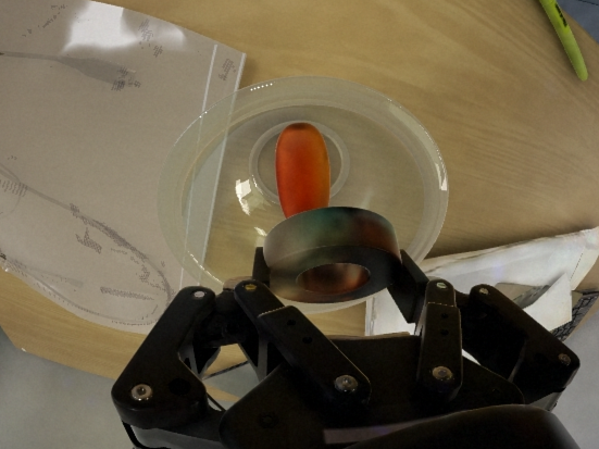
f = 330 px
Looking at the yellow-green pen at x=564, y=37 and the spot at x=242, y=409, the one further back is the yellow-green pen at x=564, y=37.
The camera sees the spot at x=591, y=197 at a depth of 0.290 meters.
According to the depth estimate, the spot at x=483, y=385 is 0.076 meters from the camera.
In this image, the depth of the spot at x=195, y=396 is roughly 0.068 meters.
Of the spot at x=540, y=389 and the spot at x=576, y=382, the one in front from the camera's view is the spot at x=540, y=389.
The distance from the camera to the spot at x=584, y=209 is 0.302 meters.
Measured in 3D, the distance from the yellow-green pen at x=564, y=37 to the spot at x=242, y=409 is 0.309 meters.
